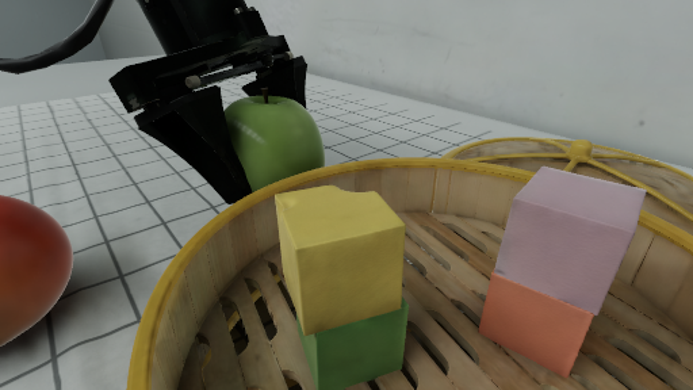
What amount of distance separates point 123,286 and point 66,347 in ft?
0.155

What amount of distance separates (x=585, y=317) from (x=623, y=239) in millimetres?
32

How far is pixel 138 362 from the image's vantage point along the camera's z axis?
103 mm

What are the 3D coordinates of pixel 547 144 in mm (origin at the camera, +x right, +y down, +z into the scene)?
(199, -50, 362)

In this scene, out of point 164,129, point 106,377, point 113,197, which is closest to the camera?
point 106,377

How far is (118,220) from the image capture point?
29.6 cm

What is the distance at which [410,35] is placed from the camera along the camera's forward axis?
59.6cm

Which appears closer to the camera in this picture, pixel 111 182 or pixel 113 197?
pixel 113 197

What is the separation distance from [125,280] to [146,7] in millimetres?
166

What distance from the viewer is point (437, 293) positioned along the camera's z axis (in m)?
0.179

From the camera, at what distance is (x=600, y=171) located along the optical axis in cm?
28.6

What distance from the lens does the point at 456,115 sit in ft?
1.769

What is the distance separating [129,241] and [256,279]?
13.8 centimetres

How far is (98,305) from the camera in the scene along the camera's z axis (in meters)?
0.213

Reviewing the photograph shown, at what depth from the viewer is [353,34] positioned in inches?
27.62

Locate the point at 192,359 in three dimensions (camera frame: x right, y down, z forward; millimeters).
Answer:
(-62, 67, 149)

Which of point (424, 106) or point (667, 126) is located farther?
point (424, 106)
